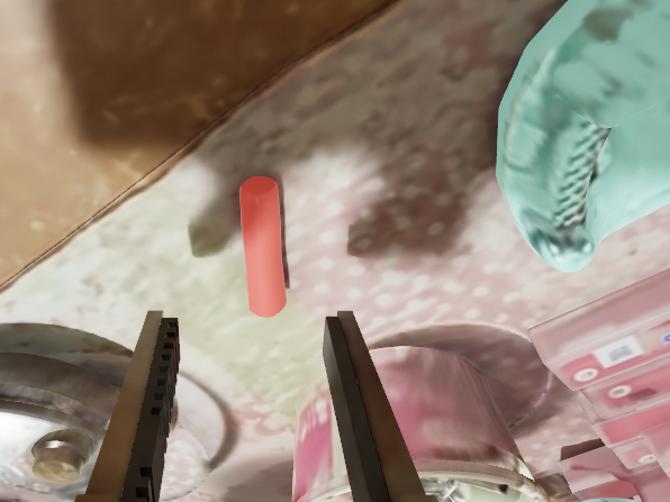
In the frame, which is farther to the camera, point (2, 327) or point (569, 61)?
point (2, 327)

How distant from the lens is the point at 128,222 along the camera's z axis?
0.469 ft

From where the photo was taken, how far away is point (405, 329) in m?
0.18

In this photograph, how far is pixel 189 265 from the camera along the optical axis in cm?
15.6

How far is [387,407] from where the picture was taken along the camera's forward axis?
0.351ft

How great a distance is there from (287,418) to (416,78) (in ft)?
0.45

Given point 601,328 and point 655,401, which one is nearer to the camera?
point 601,328

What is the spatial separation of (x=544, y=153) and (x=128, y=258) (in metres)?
0.11

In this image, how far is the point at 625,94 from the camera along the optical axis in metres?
0.11

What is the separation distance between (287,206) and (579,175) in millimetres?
66

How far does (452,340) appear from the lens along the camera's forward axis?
19.2 cm

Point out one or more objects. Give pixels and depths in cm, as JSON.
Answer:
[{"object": "tooth box", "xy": [658, 411], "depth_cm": 20.7}]

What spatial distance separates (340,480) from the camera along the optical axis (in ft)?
0.52

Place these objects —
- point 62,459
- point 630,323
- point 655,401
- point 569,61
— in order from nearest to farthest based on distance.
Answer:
point 569,61
point 62,459
point 630,323
point 655,401

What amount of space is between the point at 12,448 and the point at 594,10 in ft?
0.58

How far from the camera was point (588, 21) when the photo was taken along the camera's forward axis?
116mm

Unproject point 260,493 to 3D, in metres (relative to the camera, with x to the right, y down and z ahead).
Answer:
(-0.034, 0.110, 0.250)

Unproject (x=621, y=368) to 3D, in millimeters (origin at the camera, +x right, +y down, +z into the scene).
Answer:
(85, 36, 188)
